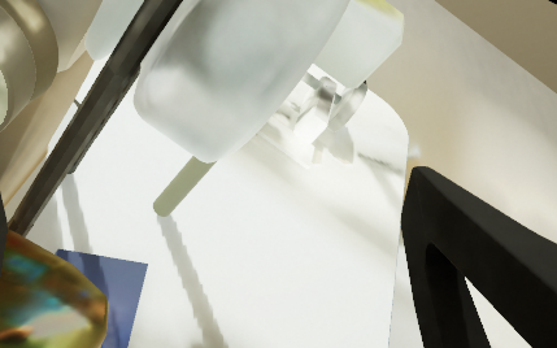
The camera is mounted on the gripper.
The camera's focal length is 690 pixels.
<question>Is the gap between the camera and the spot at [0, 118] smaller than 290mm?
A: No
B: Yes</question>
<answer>B</answer>
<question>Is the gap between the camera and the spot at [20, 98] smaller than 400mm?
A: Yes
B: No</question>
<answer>A</answer>
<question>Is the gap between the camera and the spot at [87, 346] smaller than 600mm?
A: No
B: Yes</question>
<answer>B</answer>
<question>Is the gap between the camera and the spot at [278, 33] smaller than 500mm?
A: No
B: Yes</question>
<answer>B</answer>
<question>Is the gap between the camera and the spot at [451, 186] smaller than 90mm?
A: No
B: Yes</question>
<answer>A</answer>
